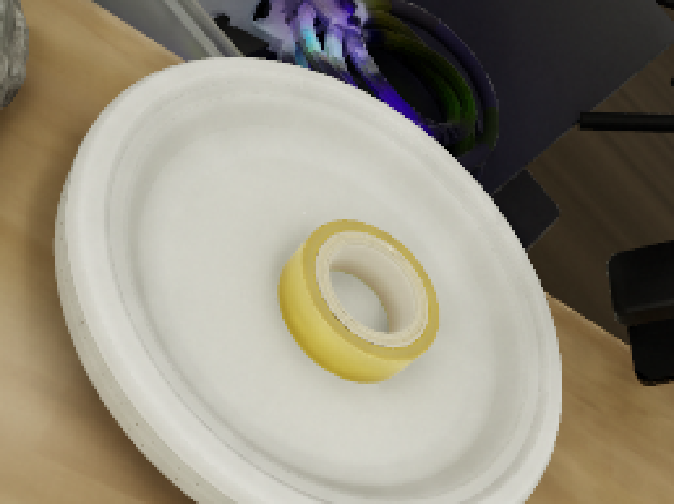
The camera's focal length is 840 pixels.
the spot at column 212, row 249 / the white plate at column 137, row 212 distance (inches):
1
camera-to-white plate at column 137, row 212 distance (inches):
8
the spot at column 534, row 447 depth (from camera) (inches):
9
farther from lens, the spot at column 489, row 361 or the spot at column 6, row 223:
spot at column 489, row 361
